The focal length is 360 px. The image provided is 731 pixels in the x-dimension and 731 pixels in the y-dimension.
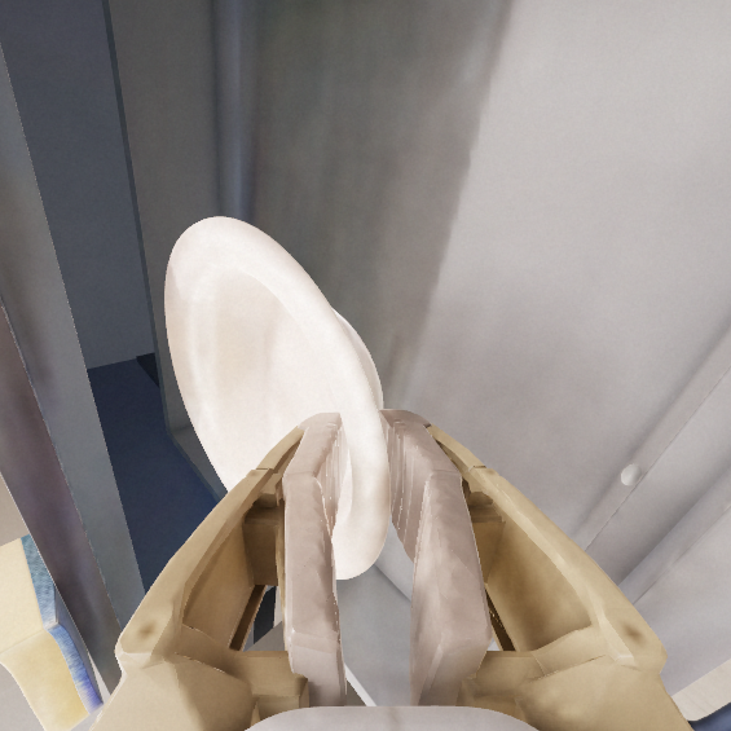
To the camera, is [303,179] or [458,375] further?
[303,179]

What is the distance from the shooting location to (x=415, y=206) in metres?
0.251

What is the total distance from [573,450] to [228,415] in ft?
0.663

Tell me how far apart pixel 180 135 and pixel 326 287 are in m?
0.223

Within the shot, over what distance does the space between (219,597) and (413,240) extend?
0.238 metres

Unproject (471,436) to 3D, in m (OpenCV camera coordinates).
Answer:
(0.076, 0.052, 0.266)

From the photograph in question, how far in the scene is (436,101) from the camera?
0.735 ft

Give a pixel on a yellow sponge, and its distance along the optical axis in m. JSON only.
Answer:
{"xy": [51, 648], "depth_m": 0.188}

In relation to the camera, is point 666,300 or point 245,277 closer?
point 245,277

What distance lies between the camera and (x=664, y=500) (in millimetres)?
117

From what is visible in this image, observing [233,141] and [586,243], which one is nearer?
[586,243]

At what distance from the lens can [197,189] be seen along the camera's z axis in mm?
398

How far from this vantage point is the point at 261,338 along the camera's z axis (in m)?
0.193

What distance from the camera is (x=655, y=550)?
0.390 feet

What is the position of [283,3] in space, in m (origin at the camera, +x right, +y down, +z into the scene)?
(-0.063, -0.276, 0.284)

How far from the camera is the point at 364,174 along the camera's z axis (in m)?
0.273

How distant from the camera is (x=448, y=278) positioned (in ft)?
0.812
